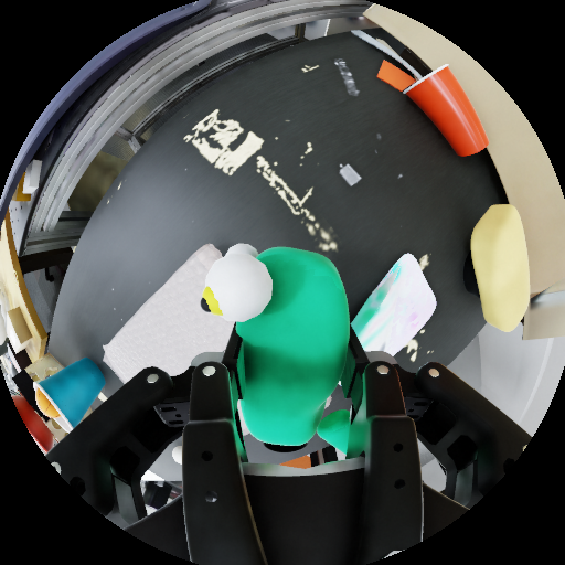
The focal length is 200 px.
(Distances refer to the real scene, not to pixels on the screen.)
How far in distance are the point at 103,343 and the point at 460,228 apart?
0.521 metres

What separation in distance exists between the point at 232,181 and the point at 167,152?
87 mm

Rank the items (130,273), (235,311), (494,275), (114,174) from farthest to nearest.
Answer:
1. (114,174)
2. (130,273)
3. (494,275)
4. (235,311)

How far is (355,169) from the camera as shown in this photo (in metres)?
0.167

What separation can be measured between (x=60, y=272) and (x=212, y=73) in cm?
161.0

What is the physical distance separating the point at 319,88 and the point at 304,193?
0.130 m

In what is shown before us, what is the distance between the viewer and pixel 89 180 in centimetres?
31.3

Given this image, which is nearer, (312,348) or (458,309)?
(312,348)

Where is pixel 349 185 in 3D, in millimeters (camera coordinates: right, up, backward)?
(64, 92, -171)

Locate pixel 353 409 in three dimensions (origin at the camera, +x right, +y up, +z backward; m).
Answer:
(0.028, -0.050, -0.065)

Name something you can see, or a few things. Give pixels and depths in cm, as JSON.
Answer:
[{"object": "green toy creature", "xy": [280, 319], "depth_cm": 7.5}, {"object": "teal cup", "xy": [85, 384], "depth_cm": 17.9}, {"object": "yellow sponge", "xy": [503, 284], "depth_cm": 11.7}, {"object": "orange cup", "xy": [445, 121], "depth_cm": 11.8}]

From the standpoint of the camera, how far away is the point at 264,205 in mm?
176

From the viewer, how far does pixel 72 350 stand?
0.721ft

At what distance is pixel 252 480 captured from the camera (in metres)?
0.028

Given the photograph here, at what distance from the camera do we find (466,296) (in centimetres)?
19.9

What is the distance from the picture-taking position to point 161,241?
0.181m

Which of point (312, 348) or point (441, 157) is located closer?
point (312, 348)

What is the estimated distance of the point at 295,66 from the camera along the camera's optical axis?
5.31 inches
